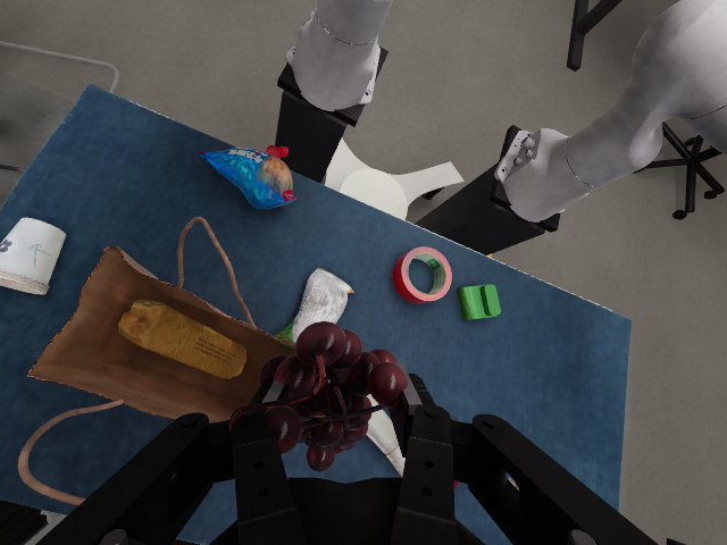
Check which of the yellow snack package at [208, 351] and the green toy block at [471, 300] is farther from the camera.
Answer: The green toy block
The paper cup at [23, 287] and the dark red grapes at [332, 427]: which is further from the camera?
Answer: The paper cup
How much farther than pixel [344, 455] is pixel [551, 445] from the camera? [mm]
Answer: Around 133 millimeters
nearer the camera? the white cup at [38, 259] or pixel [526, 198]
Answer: The white cup at [38, 259]
